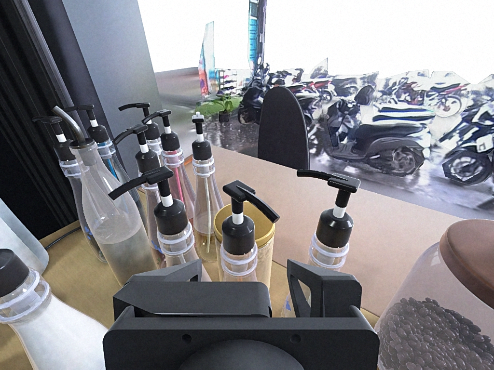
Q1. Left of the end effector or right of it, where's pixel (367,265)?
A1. right

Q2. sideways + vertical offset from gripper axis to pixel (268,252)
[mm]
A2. right by 33 millimetres, down by 50 millimetres

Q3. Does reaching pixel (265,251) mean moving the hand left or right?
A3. right

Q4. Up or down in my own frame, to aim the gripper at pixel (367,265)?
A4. down

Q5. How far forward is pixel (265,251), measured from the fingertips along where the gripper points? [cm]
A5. 11.7 centimetres

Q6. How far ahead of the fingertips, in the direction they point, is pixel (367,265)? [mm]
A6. 251 millimetres

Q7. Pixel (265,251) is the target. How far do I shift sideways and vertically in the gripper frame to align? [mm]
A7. right by 27 millimetres, down by 43 millimetres

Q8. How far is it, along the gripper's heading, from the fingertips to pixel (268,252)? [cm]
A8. 12.6 centimetres

